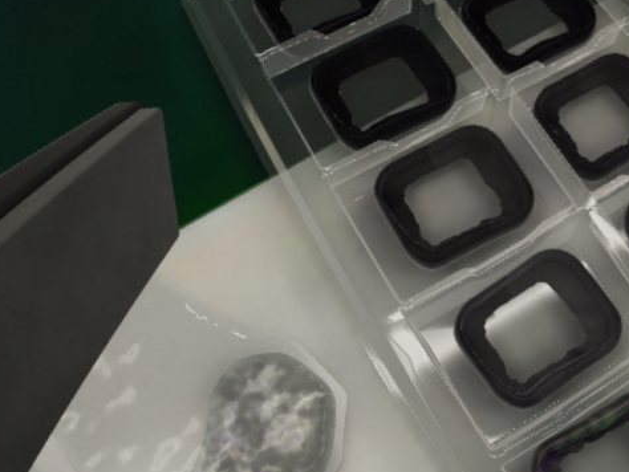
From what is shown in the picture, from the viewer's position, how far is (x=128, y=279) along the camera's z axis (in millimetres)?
86

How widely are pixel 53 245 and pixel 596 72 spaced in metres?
0.26

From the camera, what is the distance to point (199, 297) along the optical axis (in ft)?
0.89

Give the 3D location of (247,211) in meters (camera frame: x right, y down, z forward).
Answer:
(-0.027, -0.010, 0.280)

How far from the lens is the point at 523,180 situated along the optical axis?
0.25m

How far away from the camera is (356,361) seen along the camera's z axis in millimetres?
254

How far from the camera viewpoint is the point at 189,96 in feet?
1.00

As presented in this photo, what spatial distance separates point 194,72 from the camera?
309 mm

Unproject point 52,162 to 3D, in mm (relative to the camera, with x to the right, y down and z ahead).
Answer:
(-30, -8, 75)

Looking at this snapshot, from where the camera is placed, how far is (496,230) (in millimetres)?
246

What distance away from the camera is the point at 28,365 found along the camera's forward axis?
0.06m

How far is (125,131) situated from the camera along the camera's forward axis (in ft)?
0.28

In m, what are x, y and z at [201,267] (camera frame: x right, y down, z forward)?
(-0.045, 0.013, 0.275)
